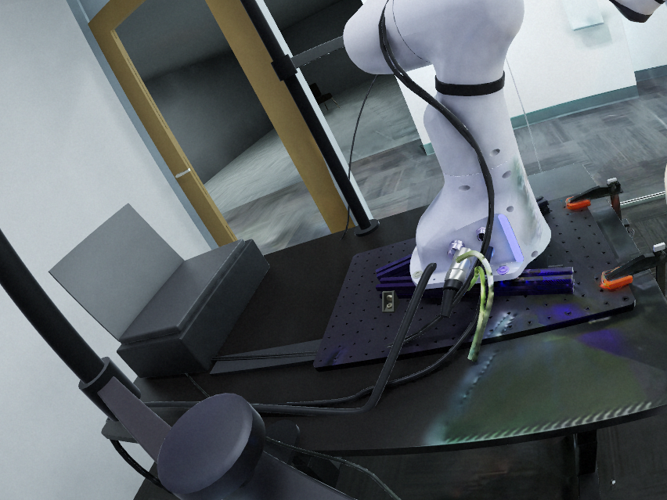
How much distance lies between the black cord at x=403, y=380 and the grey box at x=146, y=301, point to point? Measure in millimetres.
679
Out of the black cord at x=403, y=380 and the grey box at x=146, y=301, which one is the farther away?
grey box
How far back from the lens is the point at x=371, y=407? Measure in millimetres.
479
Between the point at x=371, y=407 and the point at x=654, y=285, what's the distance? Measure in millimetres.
398
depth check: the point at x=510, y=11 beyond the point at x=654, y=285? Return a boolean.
false
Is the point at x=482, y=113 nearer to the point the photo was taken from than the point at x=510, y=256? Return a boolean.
true
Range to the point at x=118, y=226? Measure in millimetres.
934
